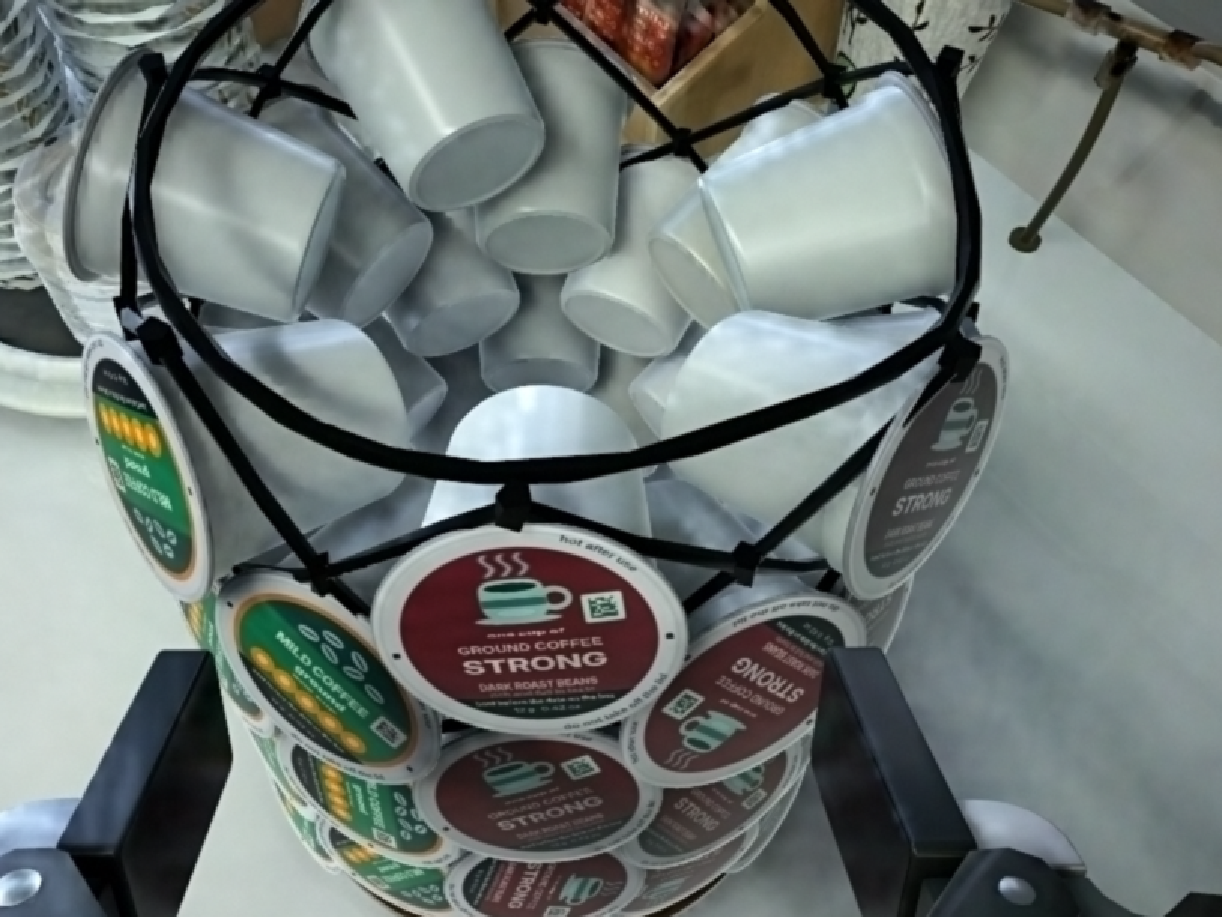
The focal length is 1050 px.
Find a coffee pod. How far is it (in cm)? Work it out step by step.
Position in the image: (484, 638)
Edges: (371, 628), (688, 628)
Size in the image = 688 - 371 = 317 px
Physical size ≈ 5.0 cm
Distance from the camera = focal length · physical size / size in the image = 1050 · 5.0 / 317 = 16.6 cm
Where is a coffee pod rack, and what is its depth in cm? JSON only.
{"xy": [134, 227], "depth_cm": 17.3}
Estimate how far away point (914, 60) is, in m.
0.198
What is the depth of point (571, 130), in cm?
26.7
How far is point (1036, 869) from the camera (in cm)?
10.6
